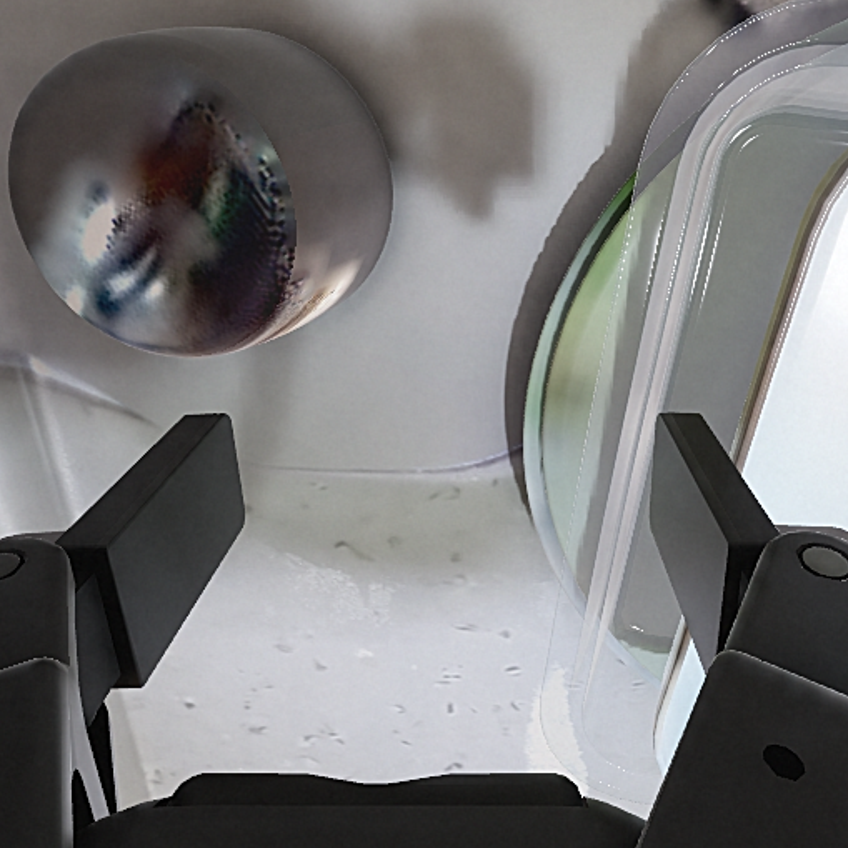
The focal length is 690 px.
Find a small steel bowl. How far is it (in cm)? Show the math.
Position in the image: (125, 147)
Endpoints: (174, 28), (228, 352)
Size in pixels = √((228 − 174)² + (352 − 28)²) = 328 px
Physical size ≈ 8.0 cm
Distance from the camera = focal length × physical size ÷ size in pixels = 690 × 8.0 ÷ 328 = 16.8 cm
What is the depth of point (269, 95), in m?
0.168
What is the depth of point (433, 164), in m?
0.216
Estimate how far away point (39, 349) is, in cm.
26.5
